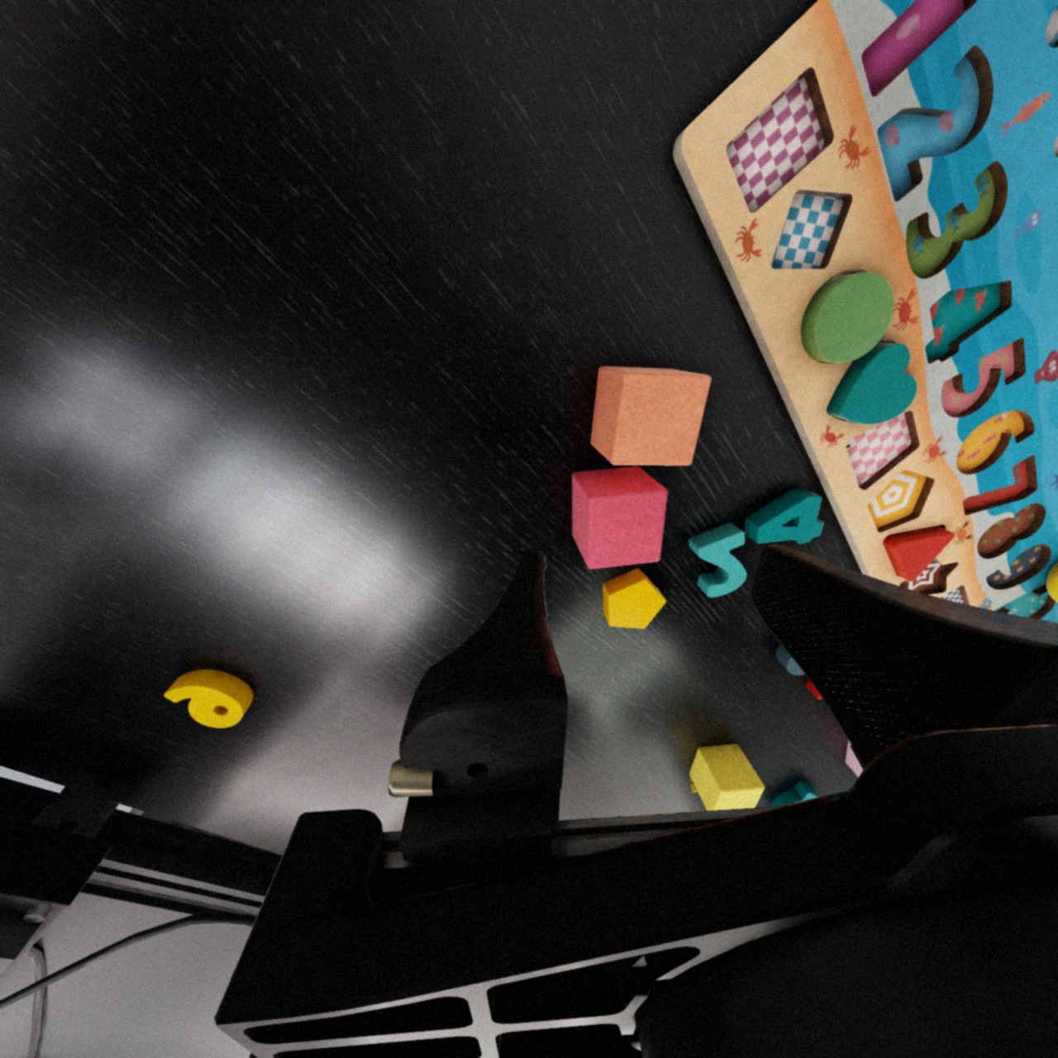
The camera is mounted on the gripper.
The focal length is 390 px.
grip width for the orange cube at (661, 413): 4 centimetres
the yellow cube at (715, 786) depth: 28 centimetres
the pinkish-red cube at (626, 514) camera range: 17 centimetres
